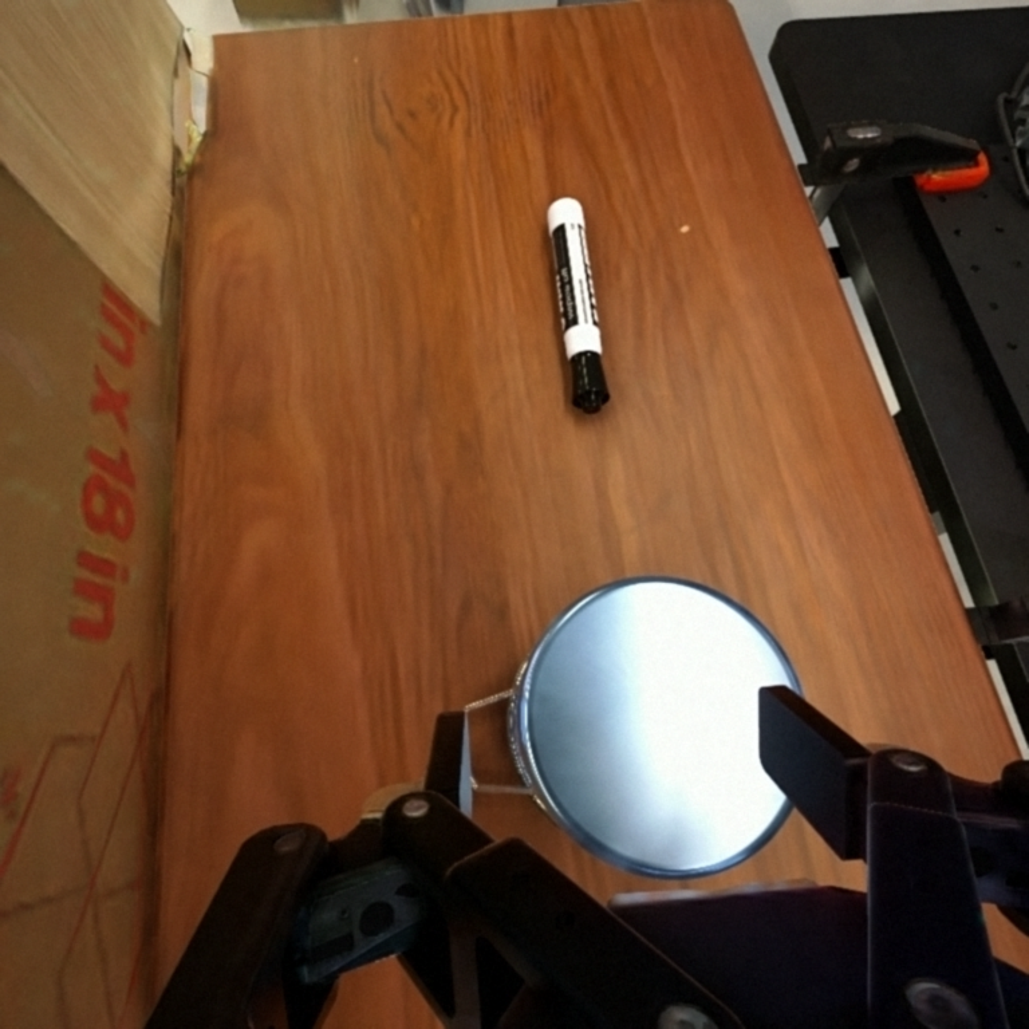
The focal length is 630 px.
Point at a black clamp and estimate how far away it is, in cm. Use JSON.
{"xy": [874, 158], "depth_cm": 34.6}
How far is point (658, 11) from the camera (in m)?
0.404
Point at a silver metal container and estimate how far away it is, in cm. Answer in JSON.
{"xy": [637, 729], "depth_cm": 19.1}
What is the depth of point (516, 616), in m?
0.271
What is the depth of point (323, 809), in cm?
24.5
